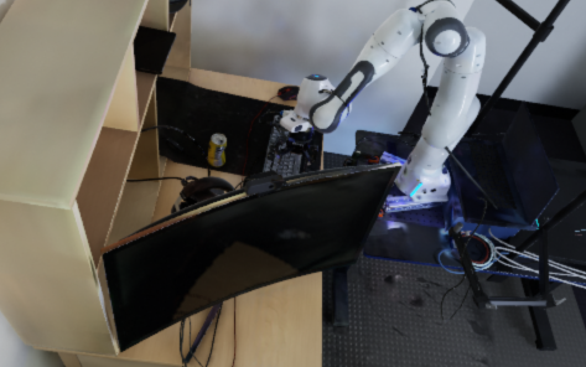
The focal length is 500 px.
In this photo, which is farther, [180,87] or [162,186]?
[180,87]

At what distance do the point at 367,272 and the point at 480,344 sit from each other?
2.051 ft

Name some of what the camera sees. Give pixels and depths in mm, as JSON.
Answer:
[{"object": "black headphones", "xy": [205, 184], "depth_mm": 1365}, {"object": "curved monitor", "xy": [333, 202], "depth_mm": 1251}, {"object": "webcam", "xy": [266, 180], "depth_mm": 1069}]

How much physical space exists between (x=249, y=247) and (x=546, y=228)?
3.233ft

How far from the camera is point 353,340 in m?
2.324

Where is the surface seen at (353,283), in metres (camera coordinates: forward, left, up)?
(2.504, -0.299, -0.499)

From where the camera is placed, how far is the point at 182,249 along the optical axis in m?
1.081

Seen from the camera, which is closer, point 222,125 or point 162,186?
point 162,186

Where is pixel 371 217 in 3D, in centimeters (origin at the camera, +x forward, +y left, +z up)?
(136.7, -20.9, -9.3)

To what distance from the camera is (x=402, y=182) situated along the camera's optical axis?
1.857 m

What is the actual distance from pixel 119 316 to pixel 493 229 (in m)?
1.354

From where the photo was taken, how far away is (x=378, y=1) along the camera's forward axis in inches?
86.60

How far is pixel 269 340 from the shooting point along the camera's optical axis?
4.802 feet

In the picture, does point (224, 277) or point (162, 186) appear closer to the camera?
point (224, 277)

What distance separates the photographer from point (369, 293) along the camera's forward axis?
249.0 centimetres

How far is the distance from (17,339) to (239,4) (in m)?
1.607

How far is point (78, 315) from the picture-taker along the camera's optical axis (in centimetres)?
111.9

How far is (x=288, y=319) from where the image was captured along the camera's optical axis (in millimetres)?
1515
